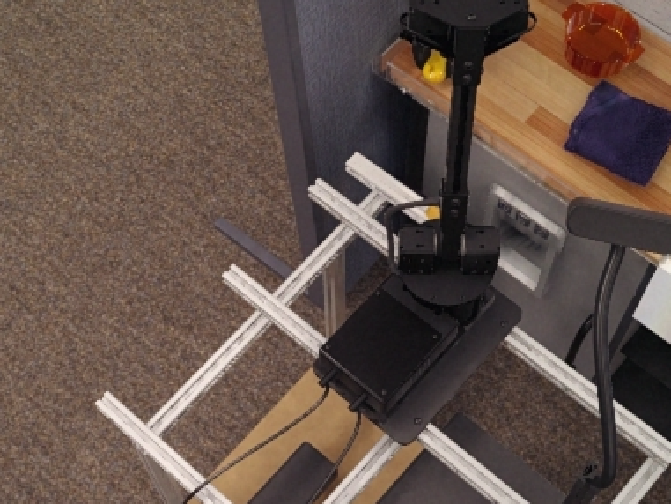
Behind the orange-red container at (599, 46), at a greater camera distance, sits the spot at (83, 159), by 0.56 metres.
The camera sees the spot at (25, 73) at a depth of 2.15 metres.
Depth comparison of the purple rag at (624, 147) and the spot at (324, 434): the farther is the spot at (324, 434).
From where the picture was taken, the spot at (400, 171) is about 1.84 metres away.
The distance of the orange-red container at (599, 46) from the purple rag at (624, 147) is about 0.15 metres.
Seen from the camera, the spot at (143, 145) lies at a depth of 2.08 metres.
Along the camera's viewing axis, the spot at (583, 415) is 1.87 metres out.
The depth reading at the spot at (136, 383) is 1.90 metres.
